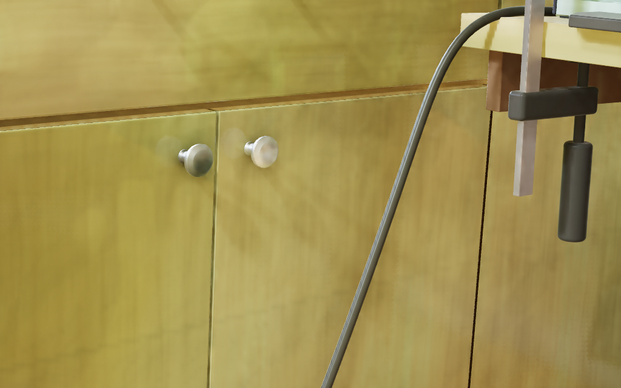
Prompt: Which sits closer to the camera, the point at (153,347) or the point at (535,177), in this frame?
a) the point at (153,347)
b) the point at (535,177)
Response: a

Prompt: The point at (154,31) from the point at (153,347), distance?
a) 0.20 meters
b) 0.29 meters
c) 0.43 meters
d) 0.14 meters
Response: b

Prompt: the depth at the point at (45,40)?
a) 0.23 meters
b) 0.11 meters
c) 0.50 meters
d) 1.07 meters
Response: d

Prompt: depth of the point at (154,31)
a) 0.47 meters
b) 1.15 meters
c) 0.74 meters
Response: b

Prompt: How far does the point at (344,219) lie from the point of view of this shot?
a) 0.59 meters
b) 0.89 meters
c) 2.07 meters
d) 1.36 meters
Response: d

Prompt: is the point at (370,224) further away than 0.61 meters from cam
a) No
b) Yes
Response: b

